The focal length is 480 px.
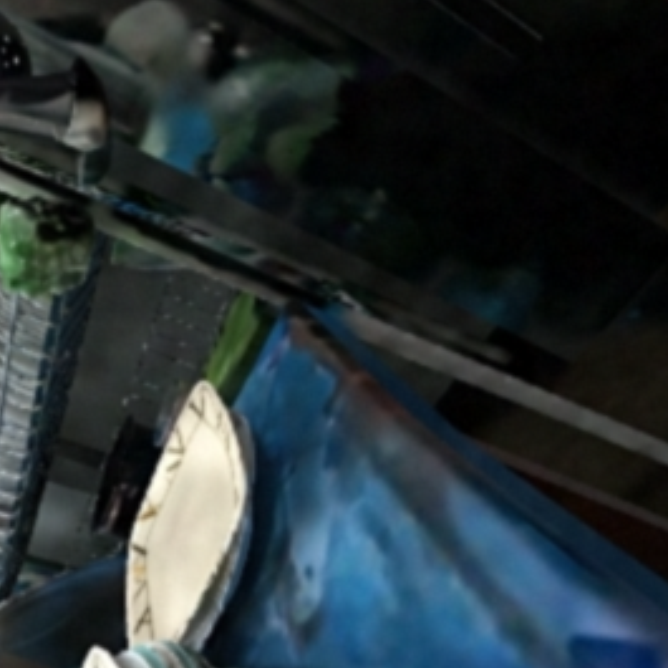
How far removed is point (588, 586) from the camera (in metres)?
0.146

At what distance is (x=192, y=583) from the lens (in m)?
0.318

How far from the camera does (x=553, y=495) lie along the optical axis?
20.56 inches

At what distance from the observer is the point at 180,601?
0.324m

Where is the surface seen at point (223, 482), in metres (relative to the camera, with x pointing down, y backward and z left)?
(0.113, -0.348, 0.084)

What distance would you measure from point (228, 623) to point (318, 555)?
108 mm

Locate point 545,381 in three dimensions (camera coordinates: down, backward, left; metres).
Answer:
(0.107, -0.916, -0.296)

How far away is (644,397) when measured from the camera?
0.782m

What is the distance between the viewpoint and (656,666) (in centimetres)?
12.3

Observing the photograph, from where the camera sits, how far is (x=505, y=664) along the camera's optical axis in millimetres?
145

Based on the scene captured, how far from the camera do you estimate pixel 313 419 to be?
32.0 cm
